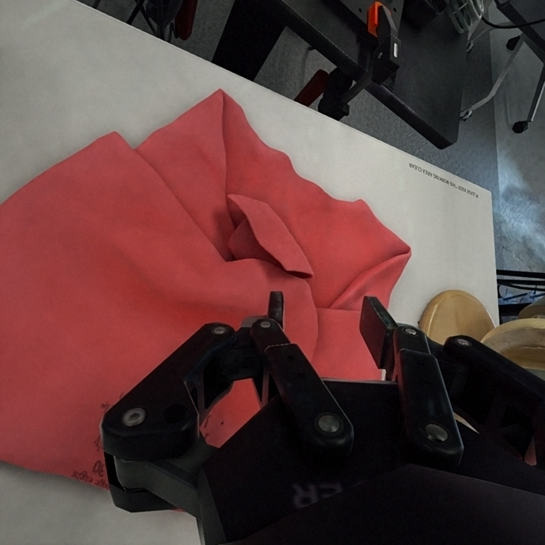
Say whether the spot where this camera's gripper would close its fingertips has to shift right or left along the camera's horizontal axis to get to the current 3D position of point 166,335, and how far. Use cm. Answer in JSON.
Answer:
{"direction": "left", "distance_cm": 10.6}

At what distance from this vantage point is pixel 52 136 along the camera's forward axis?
230mm

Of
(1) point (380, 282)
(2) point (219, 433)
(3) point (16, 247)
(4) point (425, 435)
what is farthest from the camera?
(1) point (380, 282)

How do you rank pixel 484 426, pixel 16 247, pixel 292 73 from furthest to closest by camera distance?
pixel 292 73
pixel 16 247
pixel 484 426

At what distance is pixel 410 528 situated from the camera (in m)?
0.037

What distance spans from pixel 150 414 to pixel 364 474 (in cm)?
5.3

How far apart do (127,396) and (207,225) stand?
0.636 ft

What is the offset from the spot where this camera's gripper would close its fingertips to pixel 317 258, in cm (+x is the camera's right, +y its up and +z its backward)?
(1.8, 3.4, -13.3)

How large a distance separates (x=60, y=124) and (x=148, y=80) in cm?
8.4

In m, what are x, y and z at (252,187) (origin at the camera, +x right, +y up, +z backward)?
(-0.019, 0.080, -0.292)

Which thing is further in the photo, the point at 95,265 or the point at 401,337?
the point at 95,265

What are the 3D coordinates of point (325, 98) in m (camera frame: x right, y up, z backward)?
(0.075, 0.245, -0.434)

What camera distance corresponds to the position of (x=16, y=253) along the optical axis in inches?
7.30

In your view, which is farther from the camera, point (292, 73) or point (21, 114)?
point (292, 73)

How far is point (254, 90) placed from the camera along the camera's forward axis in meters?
0.319

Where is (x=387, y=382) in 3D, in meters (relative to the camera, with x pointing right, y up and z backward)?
(0.038, -0.036, -0.101)

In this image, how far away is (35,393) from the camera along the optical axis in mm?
184

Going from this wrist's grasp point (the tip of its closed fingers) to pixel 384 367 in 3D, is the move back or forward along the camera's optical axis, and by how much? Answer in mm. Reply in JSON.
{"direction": "back", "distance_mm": 34}

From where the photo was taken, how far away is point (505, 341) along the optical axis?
0.997 ft

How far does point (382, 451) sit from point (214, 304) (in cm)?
17.2

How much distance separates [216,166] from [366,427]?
0.235 metres

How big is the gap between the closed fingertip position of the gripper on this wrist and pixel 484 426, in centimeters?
8.8

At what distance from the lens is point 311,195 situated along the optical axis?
0.316 meters

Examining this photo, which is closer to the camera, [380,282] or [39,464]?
[39,464]

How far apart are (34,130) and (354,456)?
0.941 feet

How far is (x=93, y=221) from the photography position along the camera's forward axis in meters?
0.210

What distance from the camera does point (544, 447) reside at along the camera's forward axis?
0.263 feet
